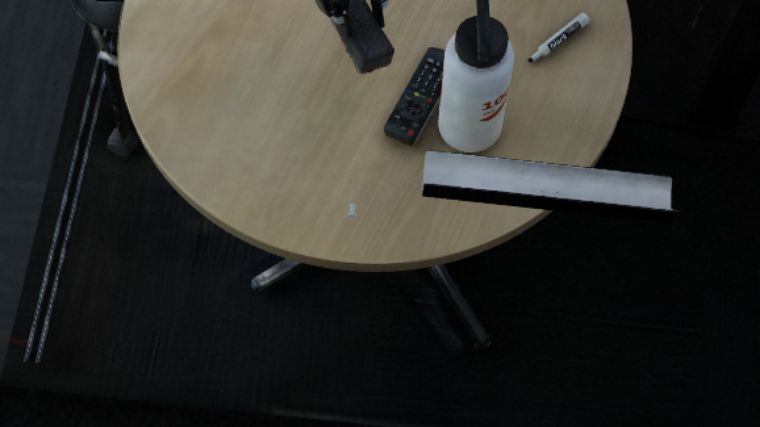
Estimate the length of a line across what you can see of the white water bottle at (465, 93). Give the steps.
True span ≈ 8.7 cm
Opposite edges: (441, 89), (506, 100)
Apparent span = sqrt((506 - 441)^2 + (100 - 89)^2) = 66 px
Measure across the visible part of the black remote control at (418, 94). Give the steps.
True span ≈ 5.0 cm
Opposite edges: (406, 87), (436, 104)
Apparent span = sqrt((436 - 406)^2 + (104 - 87)^2) = 34 px
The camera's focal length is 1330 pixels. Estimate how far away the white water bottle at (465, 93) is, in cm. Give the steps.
Depth = focal length * true span / apparent span = 1330 * 8.7 / 66 = 175.3 cm
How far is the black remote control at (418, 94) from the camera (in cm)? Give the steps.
Depth = focal length * true span / apparent span = 1330 * 5.0 / 34 = 195.6 cm
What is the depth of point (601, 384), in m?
2.41
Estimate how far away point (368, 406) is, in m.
2.40
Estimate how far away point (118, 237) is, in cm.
256.4
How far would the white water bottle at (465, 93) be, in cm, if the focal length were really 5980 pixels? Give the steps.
Depth = focal length * true span / apparent span = 5980 * 8.7 / 66 = 788.3 cm
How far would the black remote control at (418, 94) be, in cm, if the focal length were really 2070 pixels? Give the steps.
Depth = focal length * true span / apparent span = 2070 * 5.0 / 34 = 304.4 cm
